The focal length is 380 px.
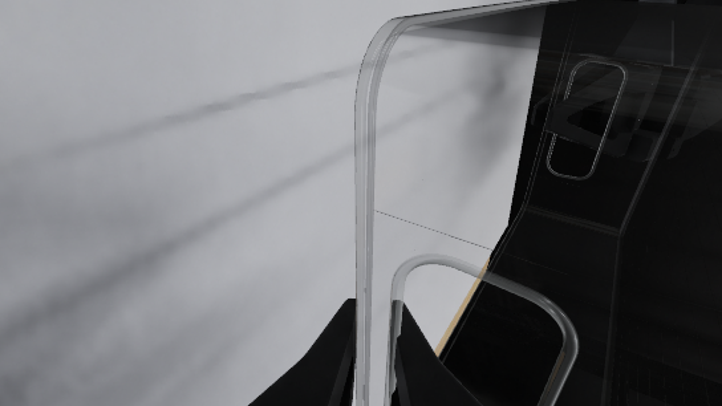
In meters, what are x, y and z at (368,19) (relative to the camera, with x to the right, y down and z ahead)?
(0.004, -0.079, 0.166)

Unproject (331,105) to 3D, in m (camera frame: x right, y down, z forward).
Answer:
(-0.012, -0.040, 0.159)

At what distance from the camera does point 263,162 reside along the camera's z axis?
0.135m

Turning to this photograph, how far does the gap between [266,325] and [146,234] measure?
0.068 metres

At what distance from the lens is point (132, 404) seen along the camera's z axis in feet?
0.370

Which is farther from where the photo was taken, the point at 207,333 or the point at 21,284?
the point at 207,333

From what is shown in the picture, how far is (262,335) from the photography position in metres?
0.155

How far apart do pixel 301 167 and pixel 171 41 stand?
0.064m

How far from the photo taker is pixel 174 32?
0.328 feet

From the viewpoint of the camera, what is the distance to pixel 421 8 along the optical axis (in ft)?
0.667

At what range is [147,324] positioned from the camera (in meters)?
0.112

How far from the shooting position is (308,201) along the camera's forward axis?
160 millimetres

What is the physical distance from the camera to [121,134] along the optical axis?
95mm

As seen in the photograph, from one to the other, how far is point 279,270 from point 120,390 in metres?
0.063

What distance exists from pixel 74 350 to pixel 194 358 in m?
0.039

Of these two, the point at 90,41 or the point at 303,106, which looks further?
the point at 303,106

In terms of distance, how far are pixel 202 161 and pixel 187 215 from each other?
17mm

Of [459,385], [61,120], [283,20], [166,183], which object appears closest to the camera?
[459,385]

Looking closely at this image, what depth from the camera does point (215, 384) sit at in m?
0.139

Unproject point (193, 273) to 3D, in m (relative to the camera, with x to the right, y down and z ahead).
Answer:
(-0.052, 0.023, 0.121)

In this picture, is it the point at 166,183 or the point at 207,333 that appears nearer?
the point at 166,183

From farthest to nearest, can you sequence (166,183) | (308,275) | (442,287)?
(442,287), (308,275), (166,183)

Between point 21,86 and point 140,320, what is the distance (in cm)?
6.4
